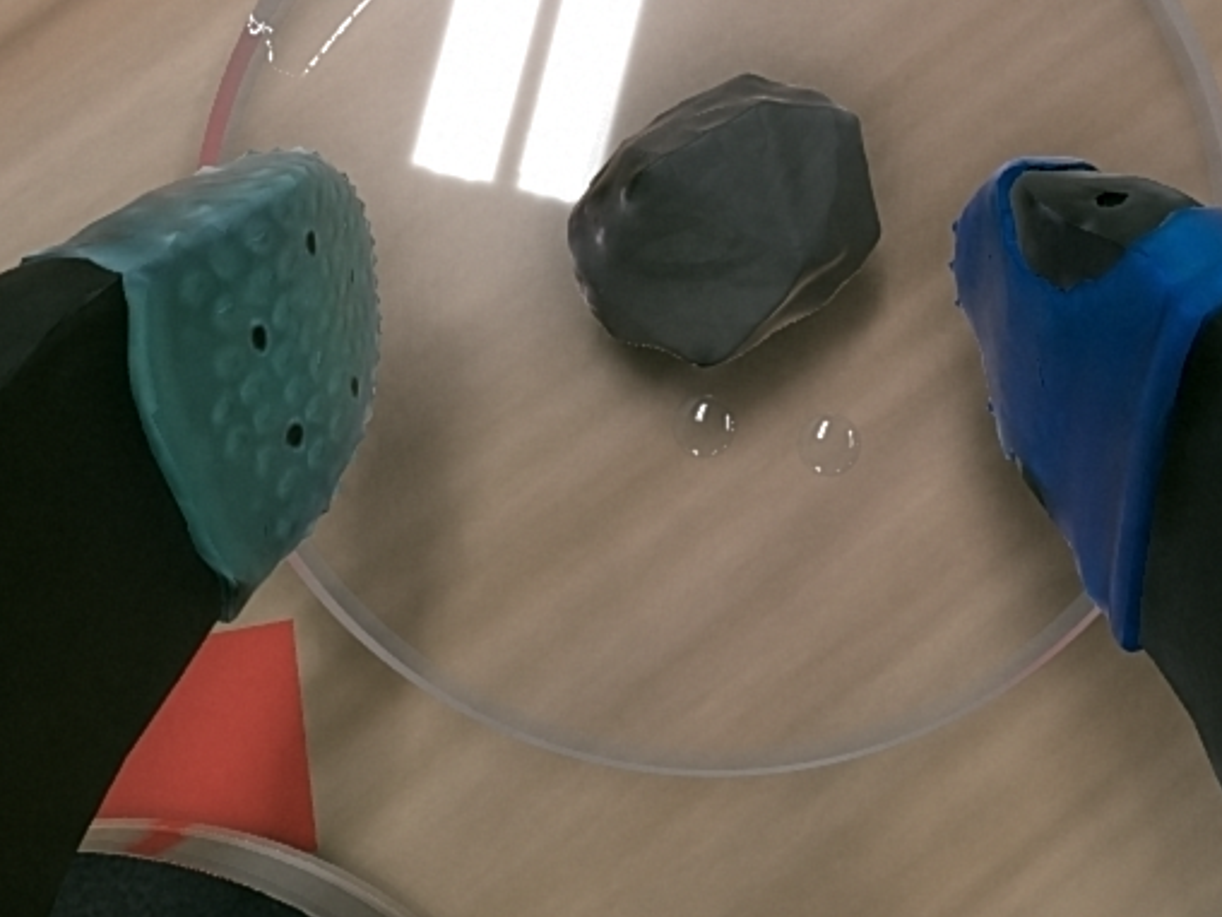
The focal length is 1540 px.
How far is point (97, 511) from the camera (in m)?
0.093
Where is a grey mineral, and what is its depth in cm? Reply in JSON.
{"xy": [795, 220], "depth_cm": 12.3}
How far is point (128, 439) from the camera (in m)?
0.095
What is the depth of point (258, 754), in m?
0.133
